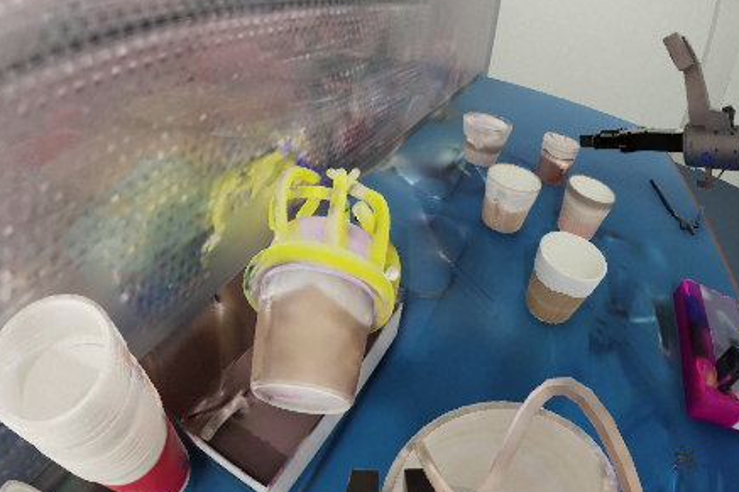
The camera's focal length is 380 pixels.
the cup @ (x=308, y=354) distance from fingertips	8.9 centimetres
